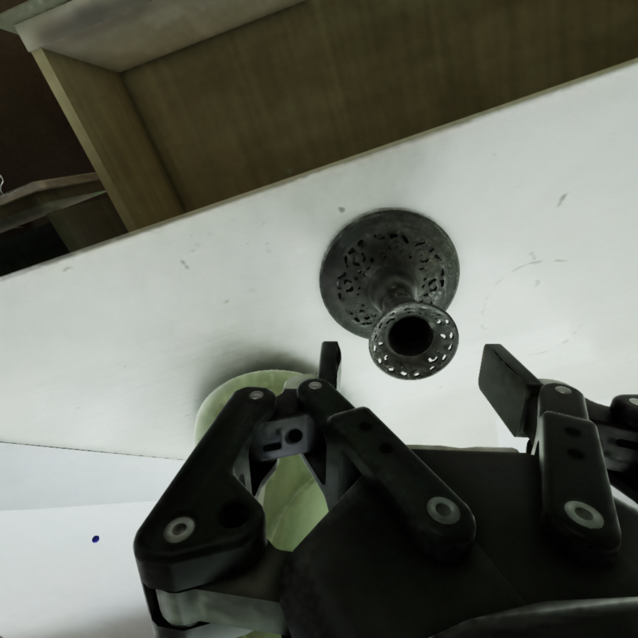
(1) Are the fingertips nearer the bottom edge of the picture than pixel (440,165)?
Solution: yes
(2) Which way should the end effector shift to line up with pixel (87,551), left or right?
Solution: left
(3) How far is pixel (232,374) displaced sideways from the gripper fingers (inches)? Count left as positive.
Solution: 4.5
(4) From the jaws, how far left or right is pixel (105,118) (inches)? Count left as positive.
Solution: 10.2
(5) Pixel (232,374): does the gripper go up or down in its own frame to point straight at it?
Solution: down
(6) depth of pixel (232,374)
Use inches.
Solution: 11.4
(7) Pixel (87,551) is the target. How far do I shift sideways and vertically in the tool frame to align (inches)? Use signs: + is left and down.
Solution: (11.3, 11.1)
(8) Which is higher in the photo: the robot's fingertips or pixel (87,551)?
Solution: the robot's fingertips
